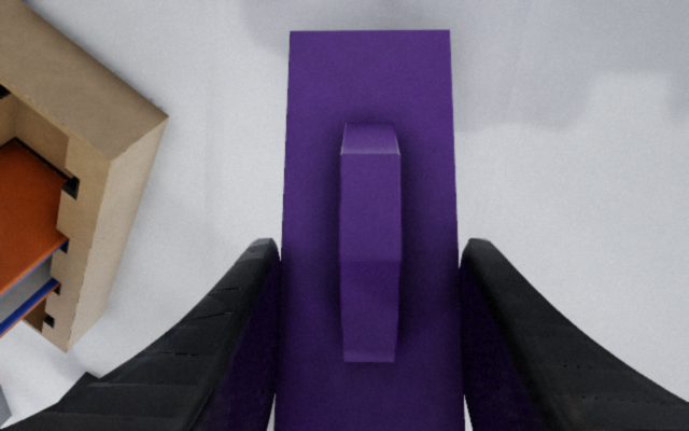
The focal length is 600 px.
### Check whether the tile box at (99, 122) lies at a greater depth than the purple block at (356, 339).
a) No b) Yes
b

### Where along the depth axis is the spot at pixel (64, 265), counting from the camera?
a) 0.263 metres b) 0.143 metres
a

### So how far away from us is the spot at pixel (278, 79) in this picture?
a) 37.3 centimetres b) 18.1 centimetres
b

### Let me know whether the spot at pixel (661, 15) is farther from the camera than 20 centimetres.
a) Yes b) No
b

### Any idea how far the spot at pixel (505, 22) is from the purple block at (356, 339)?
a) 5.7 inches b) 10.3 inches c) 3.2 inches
c

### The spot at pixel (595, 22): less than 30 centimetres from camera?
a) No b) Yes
b

